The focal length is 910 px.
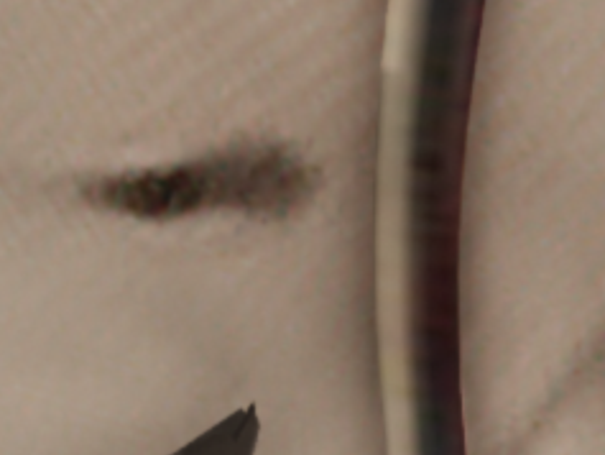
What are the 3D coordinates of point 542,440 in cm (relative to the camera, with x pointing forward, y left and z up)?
(12.1, -3.2, -2.8)

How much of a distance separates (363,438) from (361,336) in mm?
14

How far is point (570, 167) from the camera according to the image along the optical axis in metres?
0.113

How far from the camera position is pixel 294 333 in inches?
4.83

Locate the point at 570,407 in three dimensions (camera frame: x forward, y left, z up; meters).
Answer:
(0.119, -0.036, -0.024)

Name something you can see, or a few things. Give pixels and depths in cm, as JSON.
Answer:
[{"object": "long thin strip", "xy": [425, 351], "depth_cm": 11.5}]

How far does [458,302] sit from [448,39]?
3.3 cm

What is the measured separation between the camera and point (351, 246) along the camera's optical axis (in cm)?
11.9

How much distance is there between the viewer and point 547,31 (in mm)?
111

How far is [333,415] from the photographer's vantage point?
124mm

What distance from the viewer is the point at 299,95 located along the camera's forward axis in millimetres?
117

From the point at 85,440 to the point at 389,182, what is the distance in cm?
5.5

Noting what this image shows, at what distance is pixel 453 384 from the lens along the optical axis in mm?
116

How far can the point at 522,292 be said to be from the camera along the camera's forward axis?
0.117m
